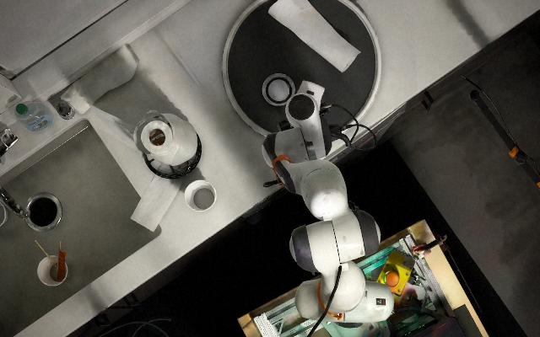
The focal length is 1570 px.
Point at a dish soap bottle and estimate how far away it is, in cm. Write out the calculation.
Position in the image: (36, 113)
Edge pixels: (19, 122), (48, 107)
Size in pixels = √((48 - 19)² + (122 - 107)²) = 33 px
True size ≈ 9.2 cm
Distance = focal length × true size / size in pixels = 1570 × 9.2 / 33 = 437.7 cm
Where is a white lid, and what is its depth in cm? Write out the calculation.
Position in the image: (277, 92)
Edge pixels: (266, 100), (290, 77)
Size in pixels = √((290 - 266)² + (100 - 77)²) = 33 px
True size ≈ 9.4 cm
Distance = focal length × true size / size in pixels = 1570 × 9.4 / 33 = 447.2 cm
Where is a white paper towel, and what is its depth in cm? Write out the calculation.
Position in the image: (296, 14)
Edge pixels: (305, 42), (324, 18)
Size in pixels = √((324 - 305)² + (42 - 18)²) = 31 px
True size ≈ 8.8 cm
Distance = focal length × true size / size in pixels = 1570 × 8.8 / 31 = 445.7 cm
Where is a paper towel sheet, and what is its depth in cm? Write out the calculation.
Position in the image: (161, 196)
Edge pixels: (146, 189), (171, 203)
Size in pixels = √((171 - 146)² + (203 - 189)²) = 29 px
True size ≈ 8.1 cm
Distance = focal length × true size / size in pixels = 1570 × 8.1 / 29 = 438.5 cm
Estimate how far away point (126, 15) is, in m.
4.396
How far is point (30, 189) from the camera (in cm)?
464.6
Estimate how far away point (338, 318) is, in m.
4.006
